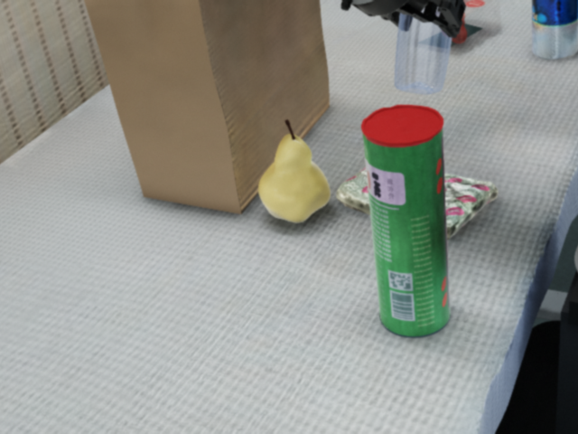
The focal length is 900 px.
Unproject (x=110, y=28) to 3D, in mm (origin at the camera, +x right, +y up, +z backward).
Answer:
(-188, 199, -957)

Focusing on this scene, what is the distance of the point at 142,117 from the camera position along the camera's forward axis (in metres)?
1.012

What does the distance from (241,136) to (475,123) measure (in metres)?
0.318

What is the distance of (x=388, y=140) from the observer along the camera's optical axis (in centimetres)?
71.5

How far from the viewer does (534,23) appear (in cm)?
124.9

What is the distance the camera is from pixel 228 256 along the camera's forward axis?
0.964 meters

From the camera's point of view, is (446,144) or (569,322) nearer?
(569,322)

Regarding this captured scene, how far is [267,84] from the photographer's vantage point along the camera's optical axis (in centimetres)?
104.8

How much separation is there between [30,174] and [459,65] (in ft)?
1.997

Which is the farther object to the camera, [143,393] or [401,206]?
[143,393]

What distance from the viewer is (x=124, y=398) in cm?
79.8

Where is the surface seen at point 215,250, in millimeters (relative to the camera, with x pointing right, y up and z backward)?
(-79, -37, -976)

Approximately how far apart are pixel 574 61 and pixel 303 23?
396 millimetres

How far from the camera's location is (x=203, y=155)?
1005 mm

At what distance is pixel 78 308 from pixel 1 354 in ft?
0.291

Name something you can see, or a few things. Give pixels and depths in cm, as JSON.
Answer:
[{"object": "yellow pear", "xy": [298, 197], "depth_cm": 95.9}, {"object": "green snack tube", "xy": [415, 189], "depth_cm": 72.9}, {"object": "clear water bottle", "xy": [431, 46], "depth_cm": 102.1}]

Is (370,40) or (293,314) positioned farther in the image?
(370,40)

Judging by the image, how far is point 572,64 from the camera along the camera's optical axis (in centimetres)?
123.9
